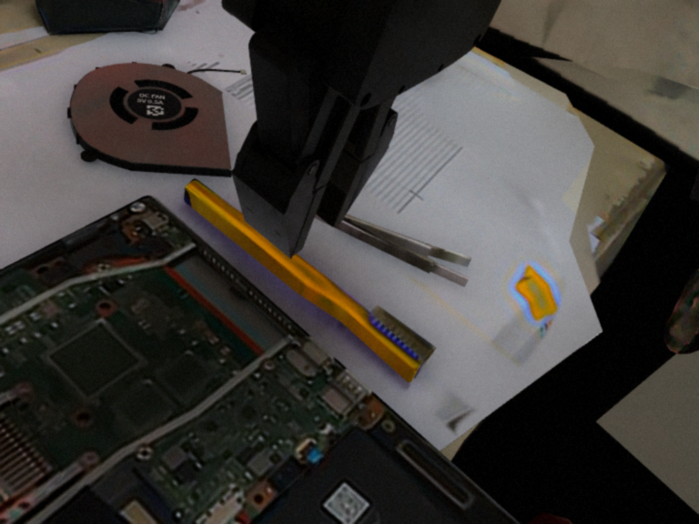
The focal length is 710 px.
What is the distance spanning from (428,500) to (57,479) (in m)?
0.121

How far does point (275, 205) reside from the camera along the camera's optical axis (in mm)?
249

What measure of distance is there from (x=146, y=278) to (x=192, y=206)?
0.063 meters

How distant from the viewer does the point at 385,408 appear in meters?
0.263

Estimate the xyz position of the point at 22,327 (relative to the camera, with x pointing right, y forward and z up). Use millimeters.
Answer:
(-116, 251, -23)

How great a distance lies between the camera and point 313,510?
23.1cm

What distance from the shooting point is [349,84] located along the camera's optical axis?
0.643ft

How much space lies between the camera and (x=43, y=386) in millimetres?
238

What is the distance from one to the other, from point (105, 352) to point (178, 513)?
0.213 ft

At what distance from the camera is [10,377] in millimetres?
237

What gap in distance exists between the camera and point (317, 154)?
24.7cm

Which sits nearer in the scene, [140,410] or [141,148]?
[140,410]

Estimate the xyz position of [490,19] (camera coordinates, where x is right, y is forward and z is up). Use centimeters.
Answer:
(4.9, 24.5, 8.4)

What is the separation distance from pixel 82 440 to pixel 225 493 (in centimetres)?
4.9

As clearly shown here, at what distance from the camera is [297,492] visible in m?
0.234

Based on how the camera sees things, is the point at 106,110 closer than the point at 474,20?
No

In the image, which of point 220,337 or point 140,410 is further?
point 220,337
